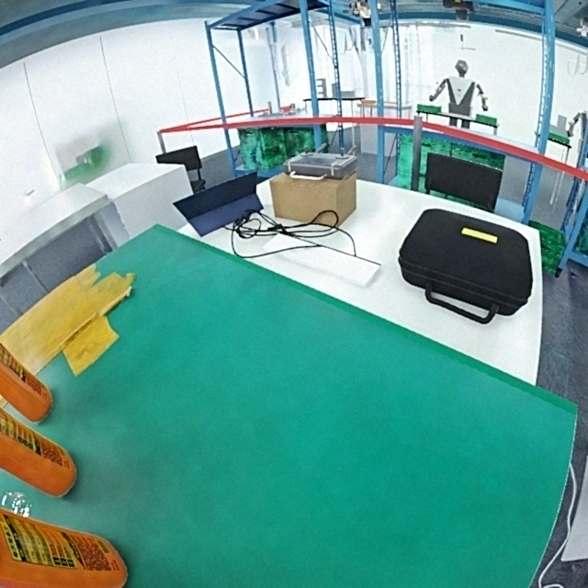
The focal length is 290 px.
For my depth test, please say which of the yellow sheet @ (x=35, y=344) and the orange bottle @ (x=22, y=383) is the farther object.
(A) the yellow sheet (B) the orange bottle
(A) the yellow sheet
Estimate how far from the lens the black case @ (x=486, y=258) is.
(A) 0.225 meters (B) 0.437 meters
(B) 0.437 meters
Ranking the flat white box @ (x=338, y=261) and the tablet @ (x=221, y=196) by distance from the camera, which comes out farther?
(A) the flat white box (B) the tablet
(B) the tablet
